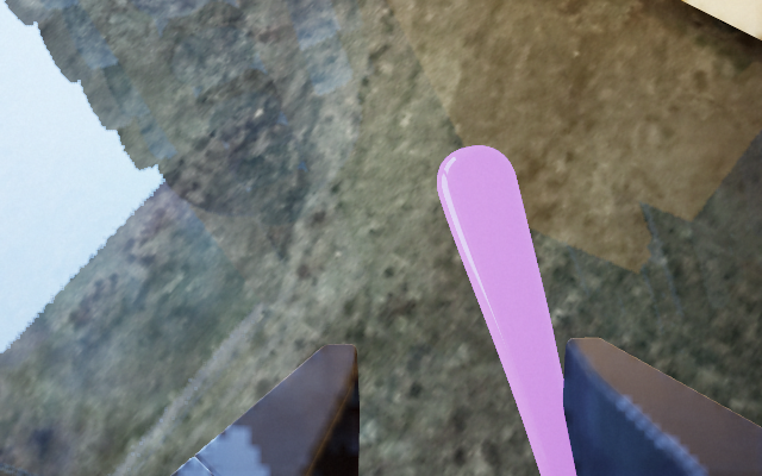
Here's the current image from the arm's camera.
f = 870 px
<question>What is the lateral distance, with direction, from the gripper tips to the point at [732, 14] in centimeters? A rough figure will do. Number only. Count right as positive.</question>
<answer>9</answer>
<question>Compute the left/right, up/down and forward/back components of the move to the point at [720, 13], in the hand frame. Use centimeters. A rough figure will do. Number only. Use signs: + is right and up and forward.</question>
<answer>(9, 3, 17)</answer>
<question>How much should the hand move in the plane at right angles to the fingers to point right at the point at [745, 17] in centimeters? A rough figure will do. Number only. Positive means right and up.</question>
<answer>(9, 3)</answer>
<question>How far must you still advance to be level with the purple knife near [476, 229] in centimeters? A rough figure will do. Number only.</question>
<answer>13</answer>
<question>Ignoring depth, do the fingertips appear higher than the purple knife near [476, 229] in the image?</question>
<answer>no</answer>
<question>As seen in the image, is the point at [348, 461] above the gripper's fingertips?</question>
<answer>no</answer>
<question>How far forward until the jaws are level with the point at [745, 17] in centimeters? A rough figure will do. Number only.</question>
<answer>16</answer>
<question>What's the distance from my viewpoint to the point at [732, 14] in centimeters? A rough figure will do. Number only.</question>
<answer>25</answer>
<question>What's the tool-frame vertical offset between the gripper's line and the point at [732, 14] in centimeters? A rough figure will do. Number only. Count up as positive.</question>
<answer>3</answer>
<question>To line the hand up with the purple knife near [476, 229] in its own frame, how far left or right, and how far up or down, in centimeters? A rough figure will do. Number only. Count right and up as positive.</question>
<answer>(2, -3)</answer>
